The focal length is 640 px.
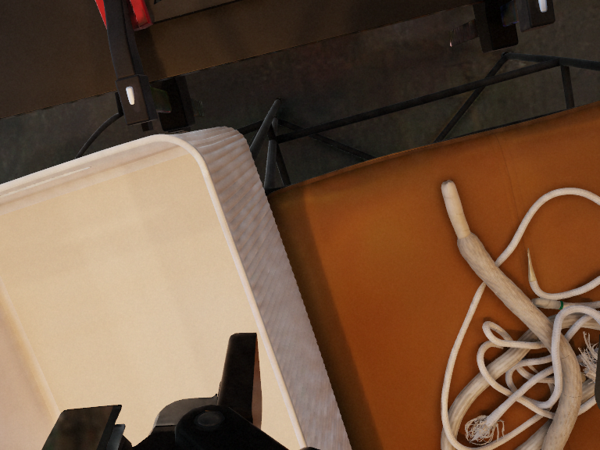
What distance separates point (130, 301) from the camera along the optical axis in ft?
1.87

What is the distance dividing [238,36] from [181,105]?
0.08 metres

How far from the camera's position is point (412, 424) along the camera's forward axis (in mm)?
593

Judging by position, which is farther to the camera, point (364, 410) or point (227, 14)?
point (364, 410)

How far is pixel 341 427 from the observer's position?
0.55 m

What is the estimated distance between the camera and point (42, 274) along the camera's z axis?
0.57 m

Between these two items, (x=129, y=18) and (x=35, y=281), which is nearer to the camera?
(x=129, y=18)

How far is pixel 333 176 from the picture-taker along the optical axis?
559 mm

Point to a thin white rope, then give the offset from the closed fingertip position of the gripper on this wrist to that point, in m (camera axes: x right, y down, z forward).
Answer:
[444,413], offset (0.100, 0.142, 0.416)

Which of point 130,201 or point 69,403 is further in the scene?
point 69,403

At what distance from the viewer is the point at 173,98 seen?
0.49 meters

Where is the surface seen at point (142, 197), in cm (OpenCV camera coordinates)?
(-13.4, -2.4, 54.3)

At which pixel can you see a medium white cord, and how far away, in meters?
[558, 322], 0.554 meters

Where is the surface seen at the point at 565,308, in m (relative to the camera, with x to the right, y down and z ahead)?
(0.234, 0.073, 0.562)

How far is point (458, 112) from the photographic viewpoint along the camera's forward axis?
48.29 inches

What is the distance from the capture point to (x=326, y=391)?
0.53 meters

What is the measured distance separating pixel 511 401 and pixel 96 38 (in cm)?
46.3

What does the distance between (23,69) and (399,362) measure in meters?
0.39

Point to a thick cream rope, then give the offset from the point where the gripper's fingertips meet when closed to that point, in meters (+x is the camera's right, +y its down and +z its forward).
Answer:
[483,263], offset (0.129, 0.003, 0.390)

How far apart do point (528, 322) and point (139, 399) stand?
0.36 metres
